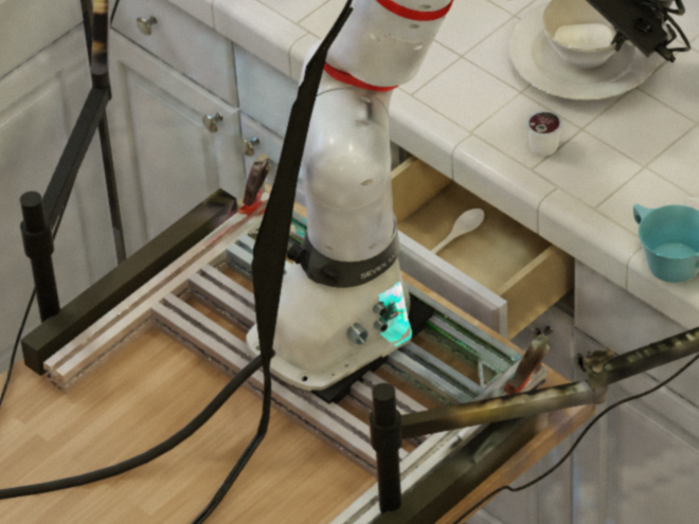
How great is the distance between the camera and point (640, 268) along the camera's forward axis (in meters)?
4.205

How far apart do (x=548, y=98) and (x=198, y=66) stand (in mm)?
606

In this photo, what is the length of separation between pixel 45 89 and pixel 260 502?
111.0 cm

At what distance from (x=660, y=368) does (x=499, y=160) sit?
1.168ft

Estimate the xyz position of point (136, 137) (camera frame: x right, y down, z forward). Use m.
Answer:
(-0.336, -0.197, 5.049)

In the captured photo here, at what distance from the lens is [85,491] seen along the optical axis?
4.057 m

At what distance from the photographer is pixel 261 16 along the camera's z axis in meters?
4.568

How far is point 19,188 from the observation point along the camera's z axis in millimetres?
4987

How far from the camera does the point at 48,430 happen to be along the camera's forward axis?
13.554 feet

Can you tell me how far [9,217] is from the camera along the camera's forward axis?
5003 millimetres

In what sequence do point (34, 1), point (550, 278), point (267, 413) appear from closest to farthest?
point (267, 413) < point (550, 278) < point (34, 1)

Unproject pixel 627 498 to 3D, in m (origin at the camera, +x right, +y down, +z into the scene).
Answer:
(0.397, 0.337, 4.581)

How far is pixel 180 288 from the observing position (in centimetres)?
425.5

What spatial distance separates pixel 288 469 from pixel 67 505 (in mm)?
284

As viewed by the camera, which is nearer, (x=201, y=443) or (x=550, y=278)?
(x=201, y=443)

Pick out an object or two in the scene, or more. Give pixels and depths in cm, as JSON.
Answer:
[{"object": "blue measuring cup", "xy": [677, 260], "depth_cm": 412.5}, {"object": "bowl", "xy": [563, 12], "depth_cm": 447.3}]

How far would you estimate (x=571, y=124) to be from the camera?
14.404 ft

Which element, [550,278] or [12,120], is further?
[12,120]
